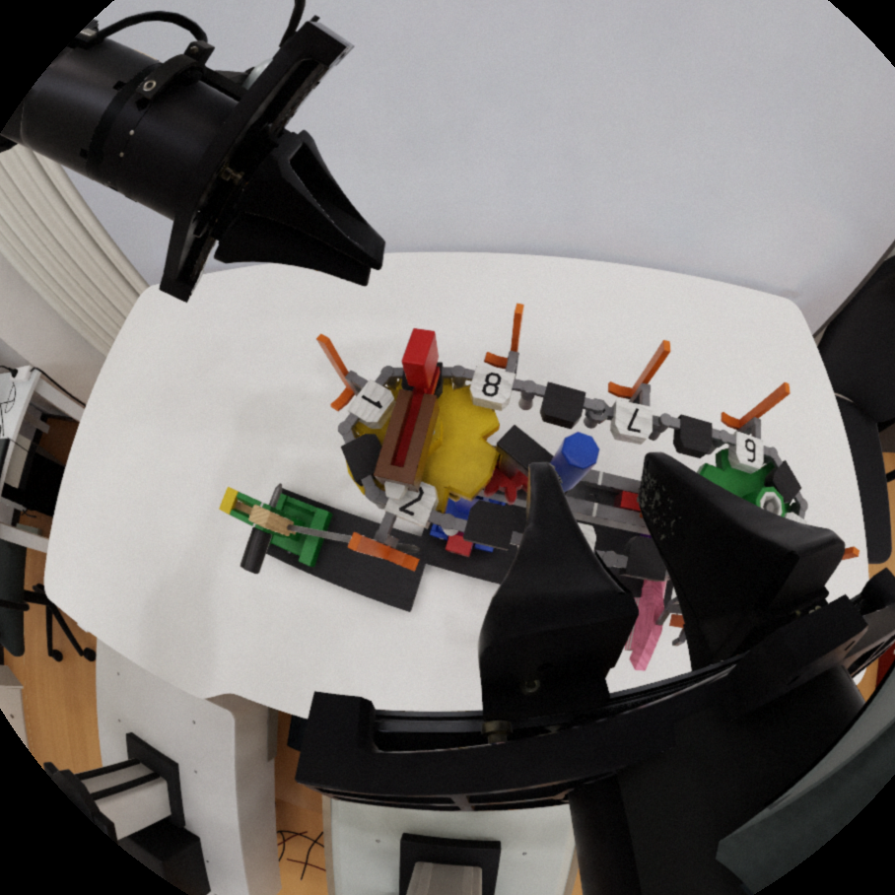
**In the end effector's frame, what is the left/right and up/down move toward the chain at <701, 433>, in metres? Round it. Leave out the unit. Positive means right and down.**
[+0.09, +0.02]

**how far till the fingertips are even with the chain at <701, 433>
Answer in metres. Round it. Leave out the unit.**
0.06

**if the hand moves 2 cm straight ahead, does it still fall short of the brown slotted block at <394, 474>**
yes

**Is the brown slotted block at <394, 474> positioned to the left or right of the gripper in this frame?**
left

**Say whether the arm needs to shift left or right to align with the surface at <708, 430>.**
right

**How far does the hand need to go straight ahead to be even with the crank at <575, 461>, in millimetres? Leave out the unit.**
11

